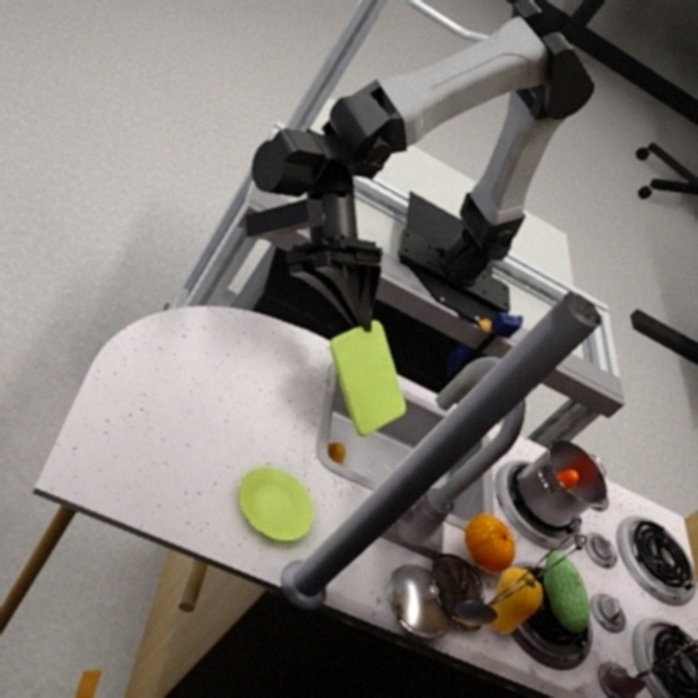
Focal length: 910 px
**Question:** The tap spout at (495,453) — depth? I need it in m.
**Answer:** 0.916

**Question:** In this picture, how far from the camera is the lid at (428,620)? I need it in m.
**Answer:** 0.955

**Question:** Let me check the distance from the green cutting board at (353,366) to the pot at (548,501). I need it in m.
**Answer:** 0.298

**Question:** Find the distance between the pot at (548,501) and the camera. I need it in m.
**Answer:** 1.117

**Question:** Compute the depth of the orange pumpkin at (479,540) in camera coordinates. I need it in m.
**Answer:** 1.031

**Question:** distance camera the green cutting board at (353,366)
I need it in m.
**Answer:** 1.051

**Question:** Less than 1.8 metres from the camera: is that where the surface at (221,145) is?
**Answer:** No.

